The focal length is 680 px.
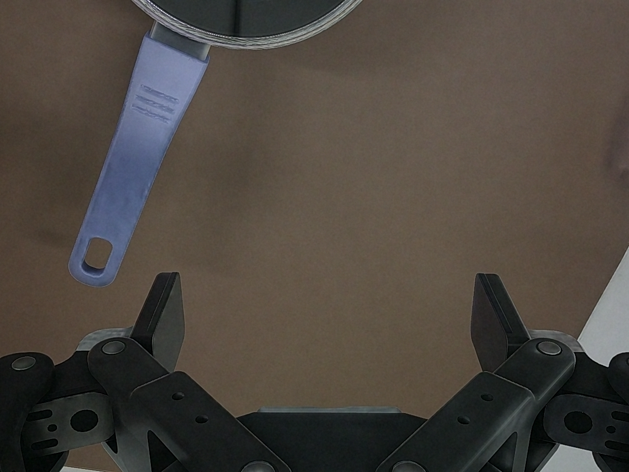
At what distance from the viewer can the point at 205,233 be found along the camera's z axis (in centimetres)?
53.6

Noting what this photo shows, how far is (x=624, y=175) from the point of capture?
0.532 m

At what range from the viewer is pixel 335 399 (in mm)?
625

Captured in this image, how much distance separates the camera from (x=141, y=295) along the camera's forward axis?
56.0cm

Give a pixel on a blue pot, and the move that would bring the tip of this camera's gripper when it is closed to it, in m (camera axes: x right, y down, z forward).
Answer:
(168, 89), offset (-0.089, -0.100, 0.187)

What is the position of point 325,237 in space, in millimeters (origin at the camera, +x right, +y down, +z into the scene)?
(8, 1, 544)

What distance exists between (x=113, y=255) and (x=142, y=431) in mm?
311

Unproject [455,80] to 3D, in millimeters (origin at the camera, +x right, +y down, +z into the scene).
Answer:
(101, -111, 489)

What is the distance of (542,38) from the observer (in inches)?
18.79

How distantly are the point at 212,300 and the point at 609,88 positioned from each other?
1.132ft

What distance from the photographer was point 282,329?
1.915 ft

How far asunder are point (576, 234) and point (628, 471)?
43.3cm

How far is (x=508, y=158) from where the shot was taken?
1.706ft

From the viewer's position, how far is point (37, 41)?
460 millimetres

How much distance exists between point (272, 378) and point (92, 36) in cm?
32.0

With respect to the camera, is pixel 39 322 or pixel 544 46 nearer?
pixel 544 46

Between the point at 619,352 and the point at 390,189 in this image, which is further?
the point at 619,352

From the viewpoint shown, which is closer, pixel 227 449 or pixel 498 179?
pixel 227 449
